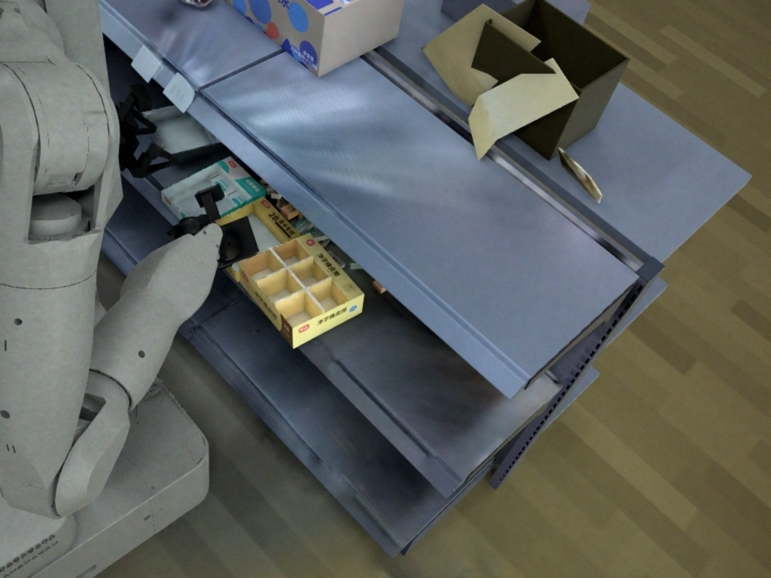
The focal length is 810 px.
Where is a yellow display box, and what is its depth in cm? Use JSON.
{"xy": [294, 250], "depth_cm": 153.8}
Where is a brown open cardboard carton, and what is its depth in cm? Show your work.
Location: (562, 62)
Edge pixels: (421, 47), (602, 112)
Size in the image = √((602 - 421)² + (112 - 47)²) = 192 px
Real size ≈ 33.4 cm
Distance = focal length · real size / size in the image = 810 · 33.4 / 192 = 140.9 cm
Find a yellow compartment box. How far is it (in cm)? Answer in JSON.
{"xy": [276, 284], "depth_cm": 147.0}
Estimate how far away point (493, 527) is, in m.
1.838
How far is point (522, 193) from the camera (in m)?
1.300
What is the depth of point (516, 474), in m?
1.925
